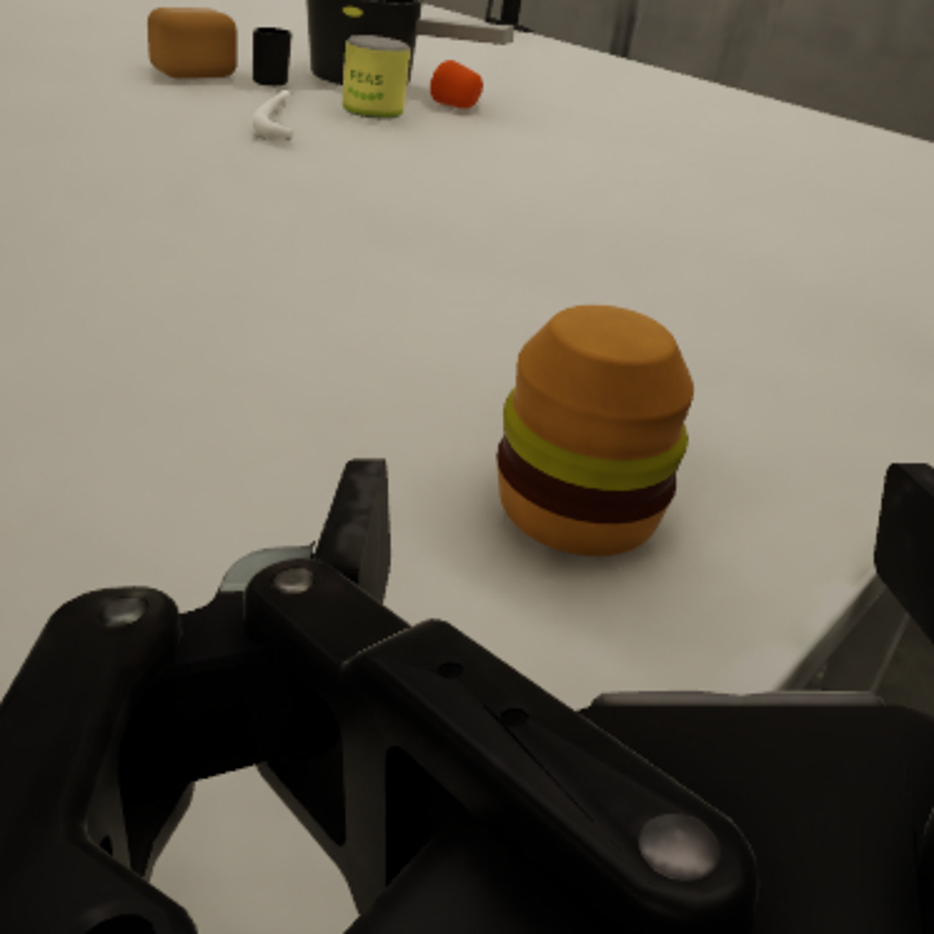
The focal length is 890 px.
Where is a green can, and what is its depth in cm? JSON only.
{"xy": [386, 96], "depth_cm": 64.0}
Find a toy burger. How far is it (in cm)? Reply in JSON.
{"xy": [614, 391], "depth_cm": 22.8}
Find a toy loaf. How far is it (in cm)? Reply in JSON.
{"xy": [204, 53], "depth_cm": 67.2}
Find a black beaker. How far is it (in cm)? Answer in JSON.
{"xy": [271, 73], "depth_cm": 68.8}
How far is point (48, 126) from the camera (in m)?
0.534
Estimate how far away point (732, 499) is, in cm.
28.5
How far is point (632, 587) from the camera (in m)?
0.243
